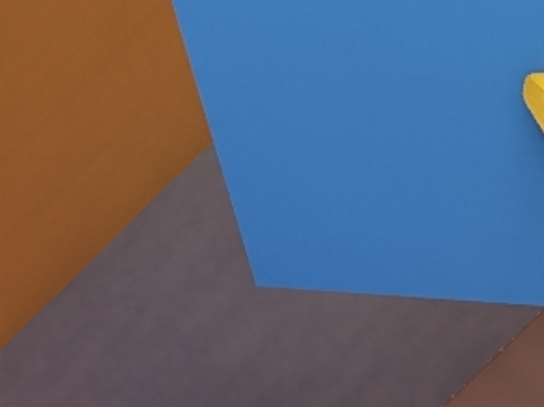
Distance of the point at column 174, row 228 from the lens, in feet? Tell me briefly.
In this image, the depth of the point at column 174, row 228 is roughly 9.8 feet.
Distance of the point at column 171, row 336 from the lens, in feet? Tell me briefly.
In this image, the depth of the point at column 171, row 336 is roughly 9.7 feet.
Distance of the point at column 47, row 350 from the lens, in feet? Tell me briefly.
In this image, the depth of the point at column 47, row 350 is roughly 9.7 feet.
